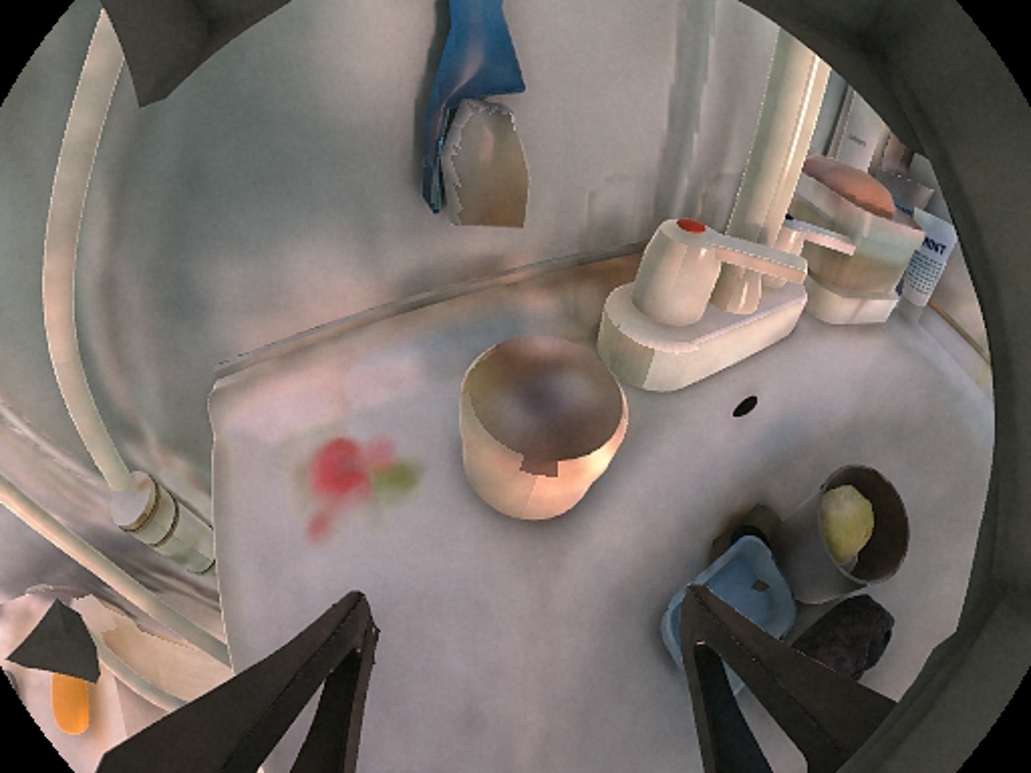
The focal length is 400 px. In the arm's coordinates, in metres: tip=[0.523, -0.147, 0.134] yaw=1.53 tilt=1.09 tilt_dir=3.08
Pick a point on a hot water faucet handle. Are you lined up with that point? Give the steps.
Hot water faucet handle: pixel (675, 290)
Going straight down, the gripper lands at: (521, 635)
Offset right in the picture ≈ 0.074 m
Offset up in the picture ≈ 0.131 m
Picture right, in the arm's axes = (cos(yaw), sin(yaw)) = (cos(1.53), sin(1.53)) = (0.041, 0.999)
Picture up, in the arm's axes = (-sin(yaw), cos(yaw)) = (-0.999, 0.041)
Move = offset right * picture right + offset up * picture up = 0.074 * (0.041, 0.999) + 0.131 * (-0.999, 0.041) = (-0.128, 0.079) m
New position = tip + move = (0.523, -0.147) + (-0.128, 0.079) = (0.395, -0.068) m
Length of the move = sqrt((-0.128)^2 + 0.079^2) = 0.150 m
Lined up (within 0.02 m)? 0.150 >= 0.02, so no
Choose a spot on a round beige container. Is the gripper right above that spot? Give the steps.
Round beige container: pixel (558, 417)
Going straight down, the gripper lands at: (521, 635)
Offset right in the picture ≈ 0.012 m
Offset up in the picture ≈ 0.064 m
Picture right, in the arm's axes = (cos(yaw), sin(yaw)) = (cos(1.53), sin(1.53)) = (0.041, 0.999)
Picture up, in the arm's axes = (-sin(yaw), cos(yaw)) = (-0.999, 0.041)
Move = offset right * picture right + offset up * picture up = 0.012 * (0.041, 0.999) + 0.064 * (-0.999, 0.041) = (-0.063, 0.015) m
New position = tip + move = (0.523, -0.147) + (-0.063, 0.015) = (0.460, -0.132) m
Length of the move = sqrt((-0.063)^2 + 0.015^2) = 0.065 m
Lined up (within 0.02 m)? 0.065 >= 0.02, so no
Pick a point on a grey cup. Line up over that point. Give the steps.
Grey cup: pixel (826, 580)
Going straight down, the gripper lands at: (521, 635)
Offset right in the picture ≈ 0.196 m
Offset up in the picture ≈ 0.008 m
Picture right, in the arm's axes = (cos(yaw), sin(yaw)) = (cos(1.53), sin(1.53)) = (0.041, 0.999)
Picture up, in the arm's axes = (-sin(yaw), cos(yaw)) = (-0.999, 0.041)
Move = offset right * picture right + offset up * picture up = 0.196 * (0.041, 0.999) + 0.008 * (-0.999, 0.041) = (0.000, 0.196) m
New position = tip + move = (0.523, -0.147) + (0.000, 0.196) = (0.523, 0.049) m
Length of the move = sqrt(0.000^2 + 0.196^2) = 0.196 m
Lined up before moving (within 0.02 m)? 0.196 >= 0.02, so no
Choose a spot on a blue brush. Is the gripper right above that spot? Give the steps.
Blue brush: pixel (498, 184)
Going straight down, the gripper lands at: (521, 635)
Offset right in the picture ≈ -0.009 m
Offset up in the picture ≈ 0.136 m
Picture right, in the arm's axes = (cos(yaw), sin(yaw)) = (cos(1.53), sin(1.53)) = (0.041, 0.999)
Picture up, in the arm's axes = (-sin(yaw), cos(yaw)) = (-0.999, 0.041)
Move = offset right * picture right + offset up * picture up = -0.009 * (0.041, 0.999) + 0.136 * (-0.999, 0.041) = (-0.136, -0.003) m
New position = tip + move = (0.523, -0.147) + (-0.136, -0.003) = (0.387, -0.150) m
Length of the move = sqrt((-0.136)^2 + (-0.003)^2) = 0.136 m
Lined up (within 0.02 m)? 0.136 >= 0.02, so no
